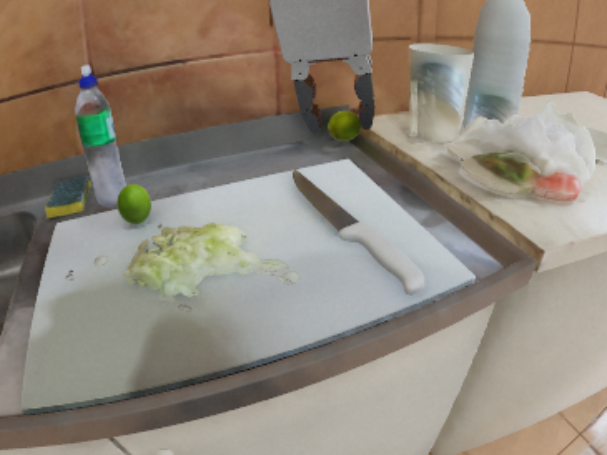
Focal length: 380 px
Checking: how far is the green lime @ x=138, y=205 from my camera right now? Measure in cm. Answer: 51.2
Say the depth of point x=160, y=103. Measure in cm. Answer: 65.8
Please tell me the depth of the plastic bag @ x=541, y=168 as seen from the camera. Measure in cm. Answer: 50.8
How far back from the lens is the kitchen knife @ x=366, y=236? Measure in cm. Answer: 46.7
